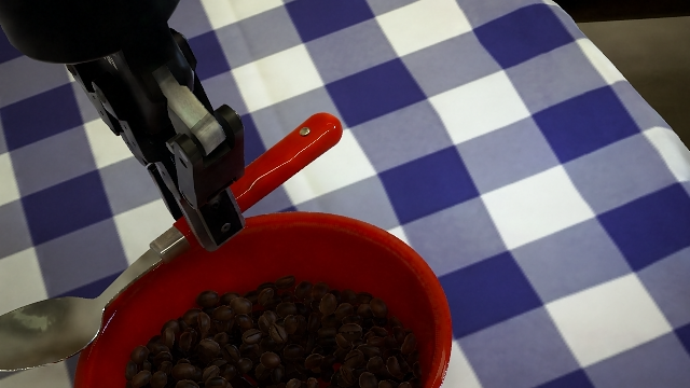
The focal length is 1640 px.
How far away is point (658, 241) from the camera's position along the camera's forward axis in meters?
0.77

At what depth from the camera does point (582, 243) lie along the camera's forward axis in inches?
30.49

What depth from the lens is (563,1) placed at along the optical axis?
1.57m

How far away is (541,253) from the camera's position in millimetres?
775

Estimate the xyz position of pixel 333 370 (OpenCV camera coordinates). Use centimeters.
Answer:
(-0.5, 7.9, 73.9)

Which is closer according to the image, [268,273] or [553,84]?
[268,273]

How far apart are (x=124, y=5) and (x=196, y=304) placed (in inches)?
8.16

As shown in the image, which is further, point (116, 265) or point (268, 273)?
point (116, 265)

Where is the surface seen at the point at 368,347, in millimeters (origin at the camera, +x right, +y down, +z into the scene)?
(10, 68, 723)

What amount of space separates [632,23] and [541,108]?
1212mm

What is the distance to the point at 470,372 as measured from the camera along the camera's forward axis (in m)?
0.73

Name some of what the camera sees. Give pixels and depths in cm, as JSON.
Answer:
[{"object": "spoon", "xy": [54, 337], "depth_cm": 68.9}]

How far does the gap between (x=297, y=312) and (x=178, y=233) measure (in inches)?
3.17

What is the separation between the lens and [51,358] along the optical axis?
2.212ft

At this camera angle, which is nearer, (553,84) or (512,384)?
(512,384)

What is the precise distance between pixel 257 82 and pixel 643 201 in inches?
9.28

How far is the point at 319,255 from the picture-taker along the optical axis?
750 mm

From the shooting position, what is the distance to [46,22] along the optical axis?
58.5 cm
